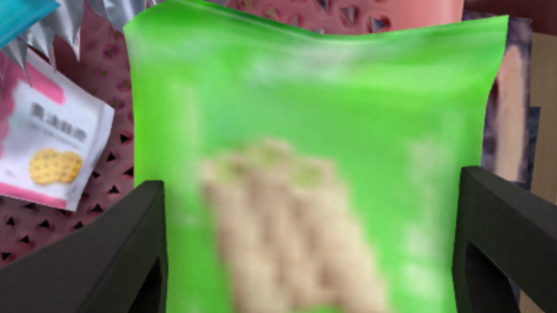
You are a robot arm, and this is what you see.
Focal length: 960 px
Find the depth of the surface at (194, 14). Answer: 14.3 cm
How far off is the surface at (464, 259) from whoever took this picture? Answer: 15.2 cm
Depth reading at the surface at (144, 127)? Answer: 15.1 cm
